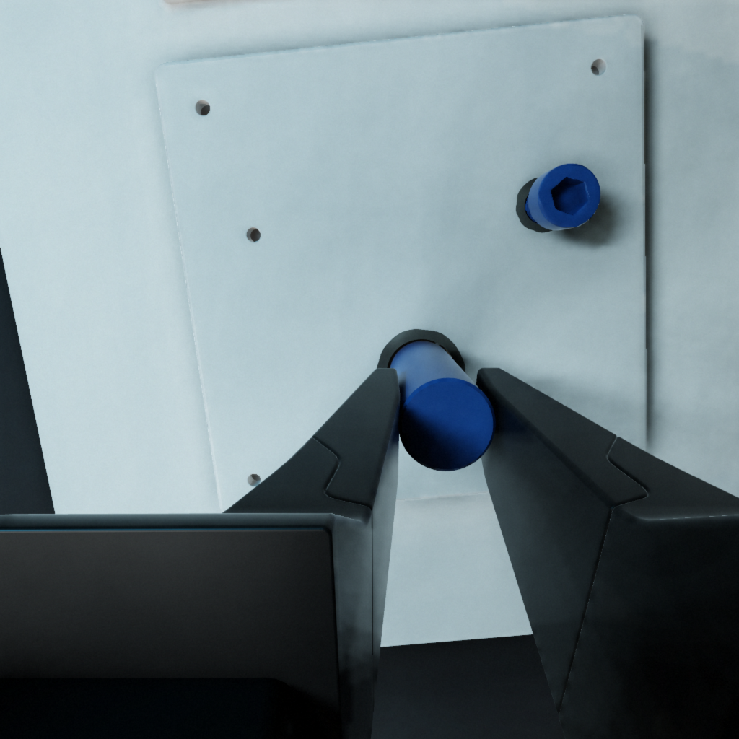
Depth reading at the small blue bolt near (565, 188)? -> approx. 116 mm
what depth is the surface at (396, 460) at -> approx. 93 mm
How far is the surface at (374, 663) from where the picture was taken? -> approx. 74 mm
Quick one: depth of the surface at (26, 491)? -> approx. 159 mm
the surface at (476, 226) further from lens than the surface at (12, 452)
(yes/no) -> no
depth of the surface at (438, 46) -> approx. 124 mm
How far is the surface at (146, 260) from me, looking through this camera? -> approx. 141 mm
